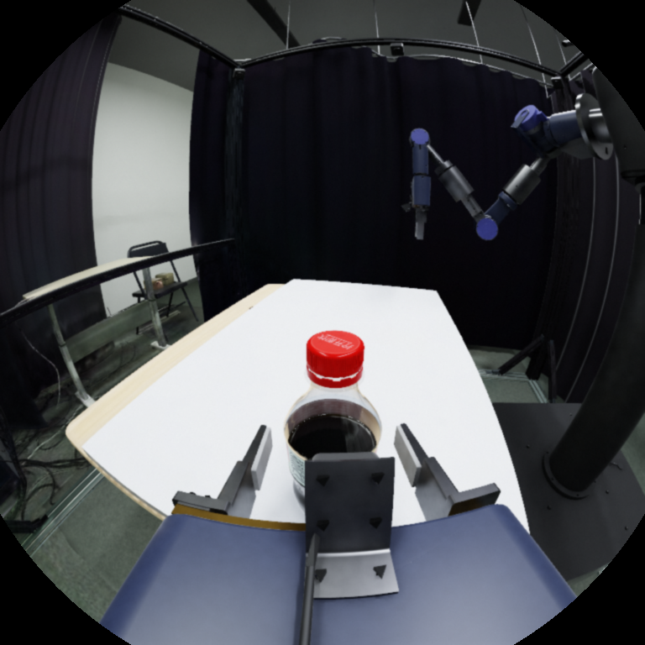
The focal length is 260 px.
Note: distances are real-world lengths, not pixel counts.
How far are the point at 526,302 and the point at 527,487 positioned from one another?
1590 millimetres

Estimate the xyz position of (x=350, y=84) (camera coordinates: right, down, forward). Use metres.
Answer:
(0.168, -1.424, 1.075)

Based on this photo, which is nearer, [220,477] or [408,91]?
[220,477]

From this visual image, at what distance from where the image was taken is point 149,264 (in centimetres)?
94.9

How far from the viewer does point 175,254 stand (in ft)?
3.574

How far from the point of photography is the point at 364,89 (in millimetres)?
1141

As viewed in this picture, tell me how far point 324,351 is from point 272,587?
0.327 ft

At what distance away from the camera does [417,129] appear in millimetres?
579

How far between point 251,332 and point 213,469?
32.3 cm

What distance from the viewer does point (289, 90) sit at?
1.192 m

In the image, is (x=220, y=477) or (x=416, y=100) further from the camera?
(x=416, y=100)

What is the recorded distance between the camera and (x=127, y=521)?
0.555 metres

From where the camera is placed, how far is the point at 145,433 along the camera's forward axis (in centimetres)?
24.4

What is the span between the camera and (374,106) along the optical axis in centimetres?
125.6

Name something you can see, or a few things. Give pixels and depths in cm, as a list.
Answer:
- red plastic bottle cap (340,363): 11.8 cm

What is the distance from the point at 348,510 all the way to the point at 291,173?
1.723m

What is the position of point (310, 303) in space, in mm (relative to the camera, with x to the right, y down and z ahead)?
(-31, -49, 666)

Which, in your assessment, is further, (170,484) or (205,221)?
(205,221)
